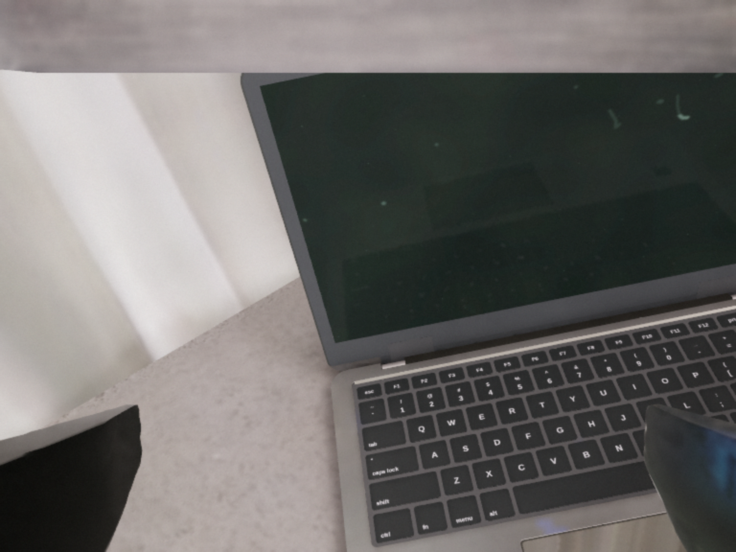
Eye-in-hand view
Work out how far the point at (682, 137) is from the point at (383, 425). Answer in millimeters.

228 millimetres

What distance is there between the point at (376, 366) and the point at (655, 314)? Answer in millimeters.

177 millimetres

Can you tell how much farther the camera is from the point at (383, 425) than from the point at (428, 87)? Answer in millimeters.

80 millimetres

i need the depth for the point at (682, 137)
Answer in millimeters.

371 millimetres

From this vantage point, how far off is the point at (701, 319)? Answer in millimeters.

435 millimetres

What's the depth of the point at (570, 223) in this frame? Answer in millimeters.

400 millimetres

